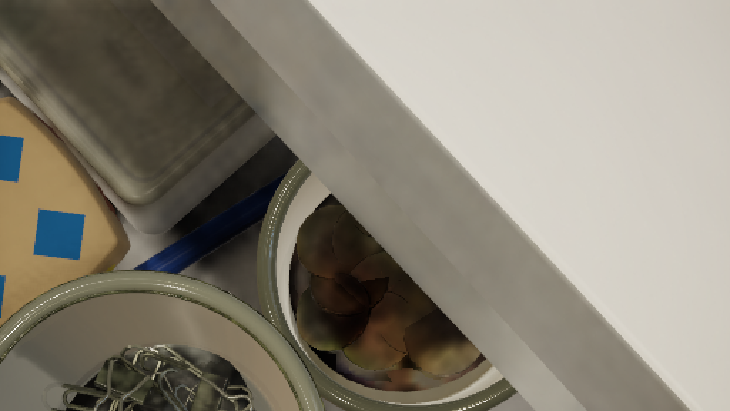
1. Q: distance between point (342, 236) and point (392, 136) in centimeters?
20.0 centimeters
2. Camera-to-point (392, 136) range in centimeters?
15.3 centimeters
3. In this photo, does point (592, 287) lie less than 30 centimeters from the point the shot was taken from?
Yes
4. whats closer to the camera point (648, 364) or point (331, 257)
Point (648, 364)
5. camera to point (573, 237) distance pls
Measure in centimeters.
14.0 centimeters
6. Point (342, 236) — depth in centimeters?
35.2 centimeters
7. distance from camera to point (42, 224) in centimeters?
33.6 centimeters
